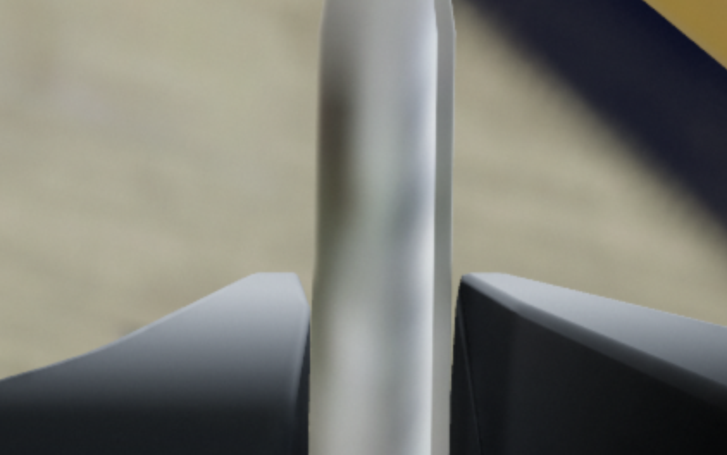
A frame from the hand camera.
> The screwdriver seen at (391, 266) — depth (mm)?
73 mm
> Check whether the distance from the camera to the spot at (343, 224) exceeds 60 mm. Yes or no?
yes
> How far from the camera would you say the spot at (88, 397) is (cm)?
3.6 cm
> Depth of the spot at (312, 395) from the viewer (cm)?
7.7 cm
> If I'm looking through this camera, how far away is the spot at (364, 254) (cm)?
7.3 cm
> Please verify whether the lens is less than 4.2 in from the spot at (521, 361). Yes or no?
yes
